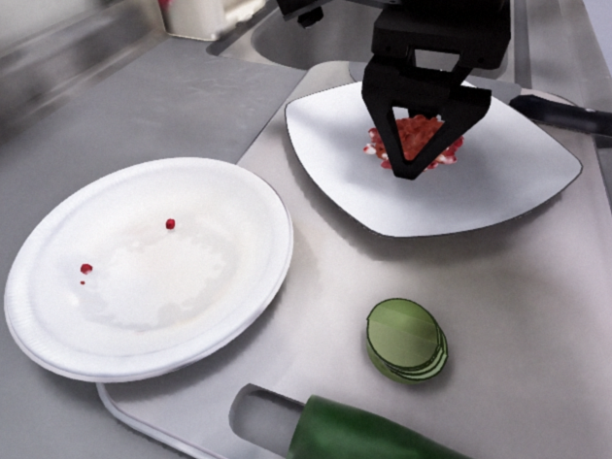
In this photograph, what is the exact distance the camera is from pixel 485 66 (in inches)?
6.84

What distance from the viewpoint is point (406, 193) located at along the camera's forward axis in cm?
24.8

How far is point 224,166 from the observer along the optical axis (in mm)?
238

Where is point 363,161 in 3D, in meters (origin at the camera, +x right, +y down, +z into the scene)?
(0.044, -0.052, 0.272)

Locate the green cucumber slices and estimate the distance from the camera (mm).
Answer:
(397, 329), 173 mm

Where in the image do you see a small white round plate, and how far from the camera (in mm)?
(77, 333), 172 mm

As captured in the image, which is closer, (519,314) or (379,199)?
(519,314)

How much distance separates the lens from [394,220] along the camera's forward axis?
8.74 inches

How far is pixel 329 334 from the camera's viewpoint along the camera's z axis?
18.7 centimetres

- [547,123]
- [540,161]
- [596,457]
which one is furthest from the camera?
[547,123]

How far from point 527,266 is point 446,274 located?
5.0 cm

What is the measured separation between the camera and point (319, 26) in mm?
708

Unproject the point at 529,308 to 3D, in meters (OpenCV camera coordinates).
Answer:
(0.122, 0.043, 0.196)

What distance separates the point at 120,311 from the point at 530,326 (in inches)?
8.59

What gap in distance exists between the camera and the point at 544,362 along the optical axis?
17.6 centimetres

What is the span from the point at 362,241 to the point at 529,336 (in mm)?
102

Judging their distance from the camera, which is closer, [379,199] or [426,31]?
[426,31]

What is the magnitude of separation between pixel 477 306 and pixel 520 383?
42 mm

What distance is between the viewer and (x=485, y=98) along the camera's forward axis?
187mm
